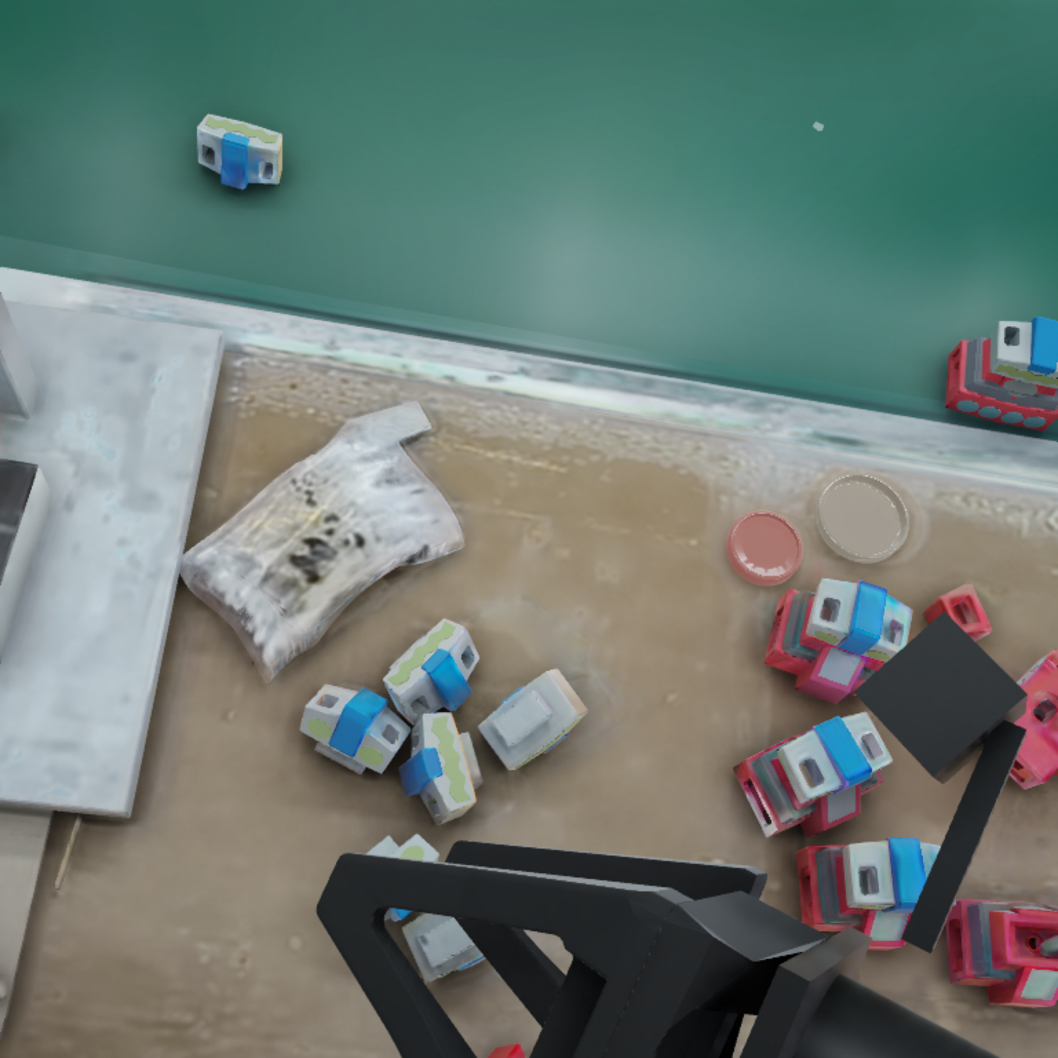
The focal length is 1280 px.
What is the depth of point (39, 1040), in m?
0.428
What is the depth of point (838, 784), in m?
0.458
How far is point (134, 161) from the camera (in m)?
0.579
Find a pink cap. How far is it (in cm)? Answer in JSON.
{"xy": [770, 546], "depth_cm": 53.6}
